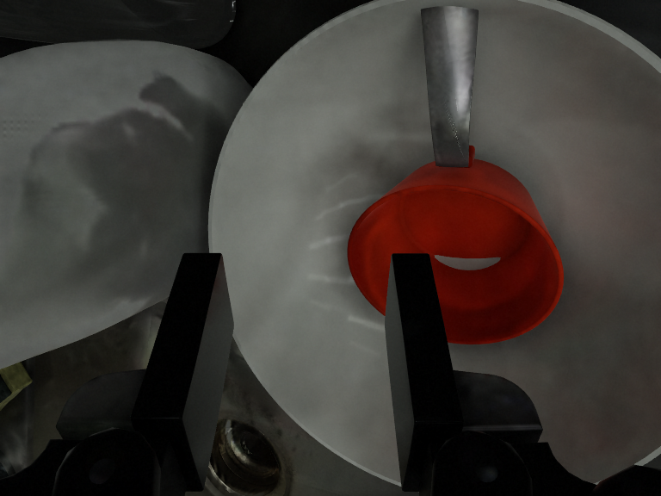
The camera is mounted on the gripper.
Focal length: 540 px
Question: I need to line up with the red cup near (466, 187). How far sideways?
Answer: Right by 1.9 inches.

Question: how far left or right do the fingers have to go to be in line with the surface at (299, 140)
Answer: Left by 0.3 inches.

Question: Please check if the fingers are aligned to the surface at (394, 159) within 1 inch. (Y/N)
Answer: N.

